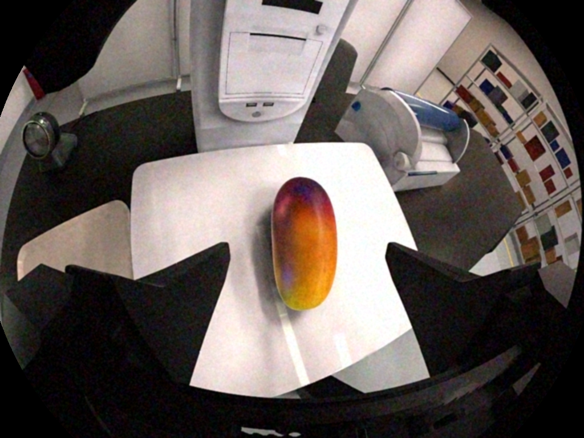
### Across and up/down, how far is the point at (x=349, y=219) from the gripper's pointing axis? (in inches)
2.5 in right, then 1.5 in down

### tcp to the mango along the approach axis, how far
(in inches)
2.6 in

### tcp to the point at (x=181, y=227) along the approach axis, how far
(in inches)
3.6 in

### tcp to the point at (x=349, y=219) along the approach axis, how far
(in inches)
6.0 in

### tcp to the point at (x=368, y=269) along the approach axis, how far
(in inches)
4.3 in

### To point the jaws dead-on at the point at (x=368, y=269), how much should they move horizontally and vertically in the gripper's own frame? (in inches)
3.2 in right, then 3.5 in down

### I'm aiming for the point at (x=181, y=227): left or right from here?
left

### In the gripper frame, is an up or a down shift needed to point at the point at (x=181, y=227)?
down

